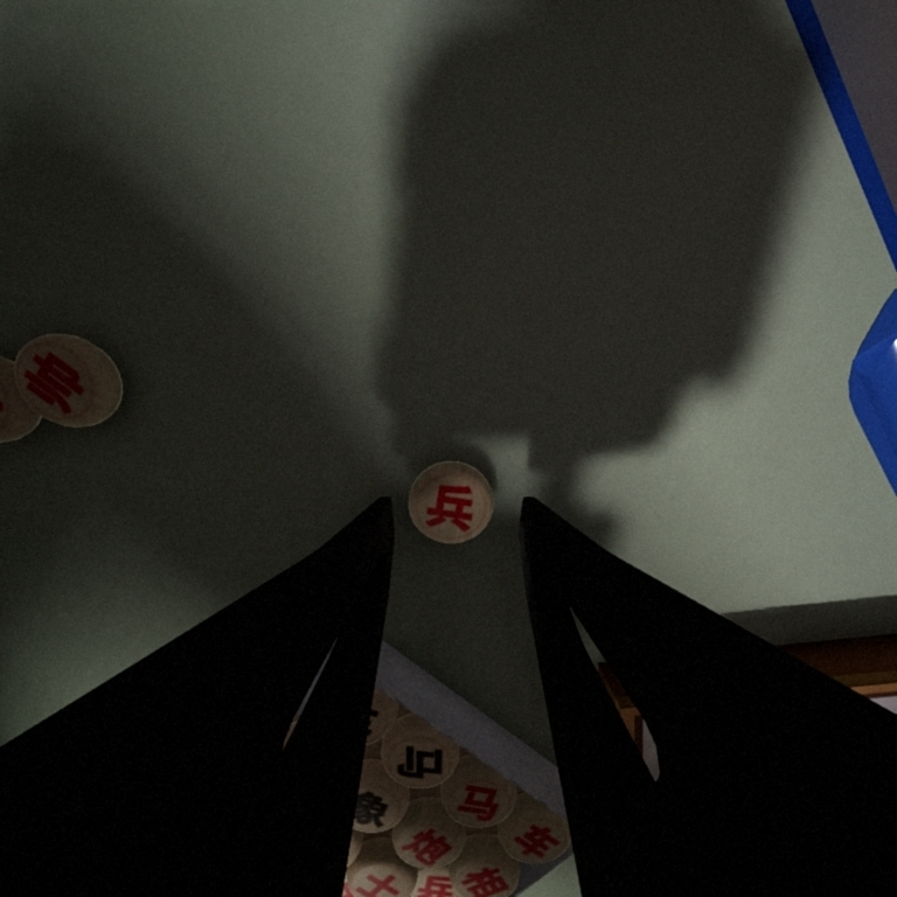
Vertical TCP aim correction toward the spot at (37, 398) (wrist cam) ... up
TCP to the spot at (465, 523) along tool axis ... 0.7 centimetres
the spot at (16, 409) target offset from the fingertips ... 12.8 centimetres left / 2.3 centimetres up / 1.9 centimetres forward
forward reach from the fingertips to the spot at (37, 398) ... 1.9 centimetres
the spot at (37, 398) horizontal side vs hand ... left
sideways alignment to the spot at (465, 523) ... 0.3 centimetres right
